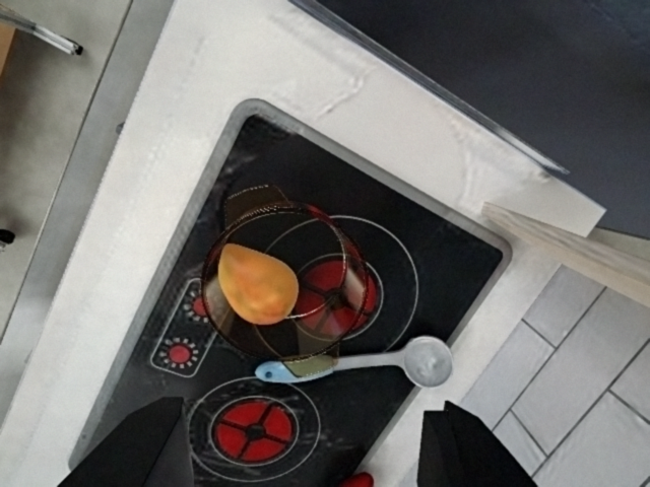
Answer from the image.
What's the along-axis gap between the gripper tips and the ladle at (434, 370)? Use a full sentence.
The approach-axis offset between the TCP and the ladle at (434, 370) is 14.1cm.

What's the along-axis gap between the gripper tips and point (220, 29)? Use a full sentence.
The approach-axis offset between the TCP and point (220, 29) is 14.9cm.

What's the along-axis gap between the gripper tips and point (180, 178)? Use a full sentence.
The approach-axis offset between the TCP and point (180, 178) is 14.1cm.

What's the along-axis gap between the gripper tips and point (543, 361)? Use a full sentence.
The approach-axis offset between the TCP and point (543, 361) is 12.7cm.

